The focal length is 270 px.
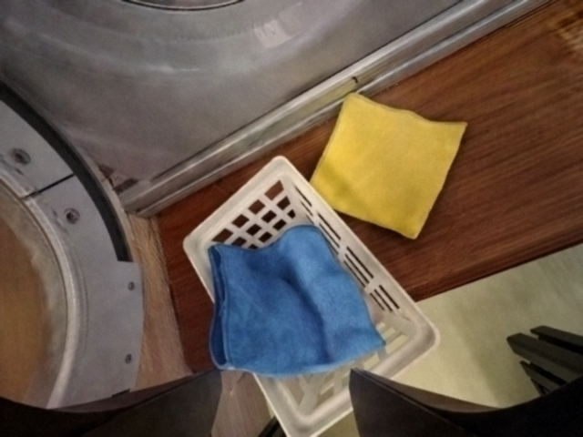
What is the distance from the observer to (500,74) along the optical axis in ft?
0.714

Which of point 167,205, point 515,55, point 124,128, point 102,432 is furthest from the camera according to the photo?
point 167,205

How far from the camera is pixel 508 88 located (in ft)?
0.700

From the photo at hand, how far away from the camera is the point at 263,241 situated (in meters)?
0.250

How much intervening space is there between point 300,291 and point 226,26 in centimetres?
19.1

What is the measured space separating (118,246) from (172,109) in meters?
0.100

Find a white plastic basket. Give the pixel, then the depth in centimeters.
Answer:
(396, 360), 15.0 centimeters

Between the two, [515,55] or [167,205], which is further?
[167,205]

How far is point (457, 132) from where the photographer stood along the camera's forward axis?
205 mm

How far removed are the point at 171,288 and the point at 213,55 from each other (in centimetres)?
20.9

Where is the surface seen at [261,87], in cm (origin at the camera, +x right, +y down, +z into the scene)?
(-2.2, -9.8, 20.5)

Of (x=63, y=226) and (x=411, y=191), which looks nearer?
(x=63, y=226)

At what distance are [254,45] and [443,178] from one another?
0.164 m

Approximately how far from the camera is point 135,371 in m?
0.154

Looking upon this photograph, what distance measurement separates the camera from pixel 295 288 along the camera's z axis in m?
0.205

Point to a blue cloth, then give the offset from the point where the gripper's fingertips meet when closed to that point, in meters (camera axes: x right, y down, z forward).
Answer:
(296, 300), offset (0.006, -0.009, 0.073)

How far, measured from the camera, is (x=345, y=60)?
8.30 inches

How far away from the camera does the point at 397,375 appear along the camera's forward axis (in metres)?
0.140

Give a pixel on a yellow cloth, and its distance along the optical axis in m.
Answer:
[384, 153], 0.224 m

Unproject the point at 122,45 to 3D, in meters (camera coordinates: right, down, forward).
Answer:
(-0.099, -0.102, 0.160)
